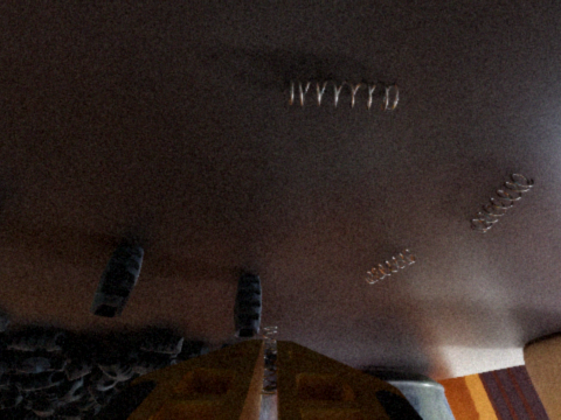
In camera coordinates, the spot at (171, 292) has a depth of 11.5 centimeters.
From the lens, the spot at (496, 348) is about 20.1 centimeters away.
The depth gap between the spot at (247, 184) and the farther spot at (150, 301) is 5.3 centimeters.
